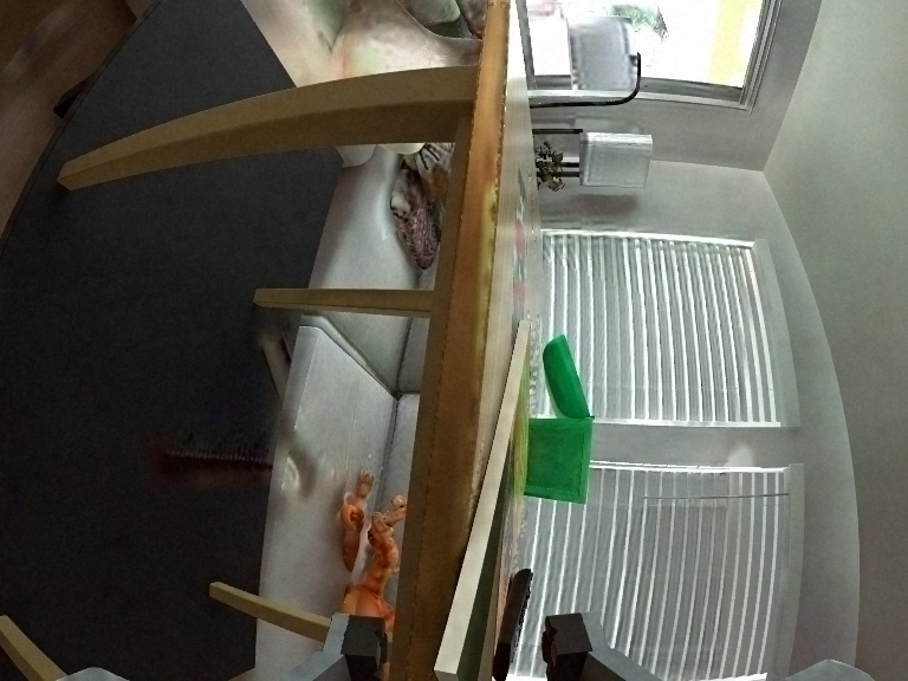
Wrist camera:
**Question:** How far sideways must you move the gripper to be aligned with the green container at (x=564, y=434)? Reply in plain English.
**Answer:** The lateral shift required before the jaws line up with the green container at (x=564, y=434) is 9.4cm to the right.

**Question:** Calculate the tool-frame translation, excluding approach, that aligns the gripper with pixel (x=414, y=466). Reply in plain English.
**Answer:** The sideways and vertical offset from the gripper's axis to pixel (x=414, y=466) is 2.1cm to the left and 1.4cm up.

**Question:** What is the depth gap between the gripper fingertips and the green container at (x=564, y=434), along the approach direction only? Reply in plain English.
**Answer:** The gripper's remaining advance to be level with the green container at (x=564, y=434) is 25.9cm.

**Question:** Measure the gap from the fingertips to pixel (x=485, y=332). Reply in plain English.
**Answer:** Straight-line range from the fingertips to pixel (x=485, y=332): 9.4cm.

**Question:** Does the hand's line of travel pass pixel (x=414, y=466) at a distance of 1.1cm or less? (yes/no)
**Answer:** no

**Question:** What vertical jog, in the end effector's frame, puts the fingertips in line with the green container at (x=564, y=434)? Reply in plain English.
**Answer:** For the arm to point straight at the green container at (x=564, y=434), its up/down shift in the gripper frame is 5.4cm down.

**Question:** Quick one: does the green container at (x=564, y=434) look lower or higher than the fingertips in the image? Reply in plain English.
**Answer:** The green container at (x=564, y=434) is higher in the image.

